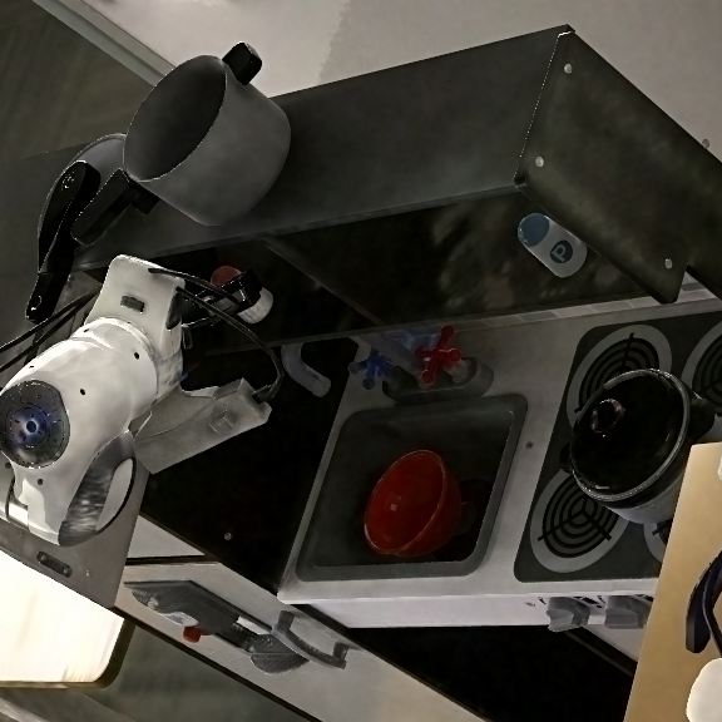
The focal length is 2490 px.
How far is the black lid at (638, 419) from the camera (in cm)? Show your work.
True span ≈ 11.9 cm
Edges: (577, 481), (677, 381)
Span in pixels = √((677 − 577)² + (481 − 381)²) = 141 px
Depth = focal length × true span / span in pixels = 2490 × 11.9 / 141 = 210.1 cm
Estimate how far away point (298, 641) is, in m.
2.469
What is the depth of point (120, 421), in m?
2.020
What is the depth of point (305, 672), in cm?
265.6
